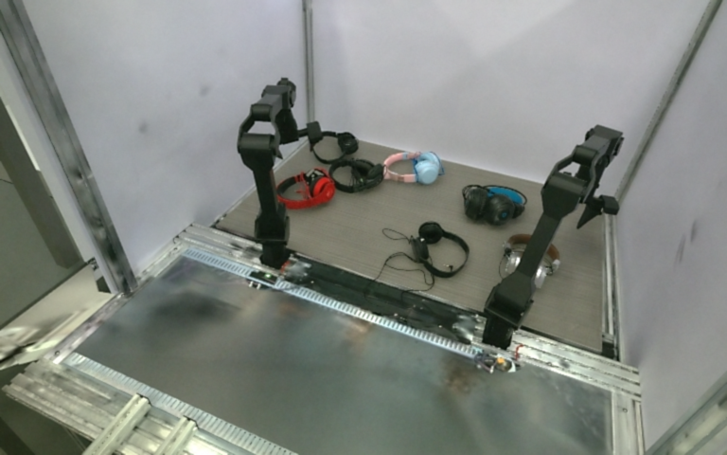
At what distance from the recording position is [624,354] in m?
1.07

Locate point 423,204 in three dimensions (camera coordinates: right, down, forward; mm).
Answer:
(202, -78, 1468)

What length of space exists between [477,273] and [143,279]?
90.4cm

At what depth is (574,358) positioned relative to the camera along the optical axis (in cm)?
101.2

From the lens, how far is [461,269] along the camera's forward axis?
1219 millimetres

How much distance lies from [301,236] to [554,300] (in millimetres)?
726

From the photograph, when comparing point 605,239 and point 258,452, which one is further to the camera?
point 605,239

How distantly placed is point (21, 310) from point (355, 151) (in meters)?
1.11

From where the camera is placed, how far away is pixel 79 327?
102.0cm

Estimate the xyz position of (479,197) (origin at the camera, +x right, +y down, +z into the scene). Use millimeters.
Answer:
(356, -92, 1343)

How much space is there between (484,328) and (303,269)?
495mm

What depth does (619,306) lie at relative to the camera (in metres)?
1.19

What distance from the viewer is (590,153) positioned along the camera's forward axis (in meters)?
0.91

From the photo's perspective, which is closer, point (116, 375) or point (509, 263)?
point (116, 375)

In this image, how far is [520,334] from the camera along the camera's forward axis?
106.7 centimetres

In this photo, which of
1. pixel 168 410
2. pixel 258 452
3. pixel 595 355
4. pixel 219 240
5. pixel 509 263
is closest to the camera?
pixel 258 452

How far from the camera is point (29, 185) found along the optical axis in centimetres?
100.4
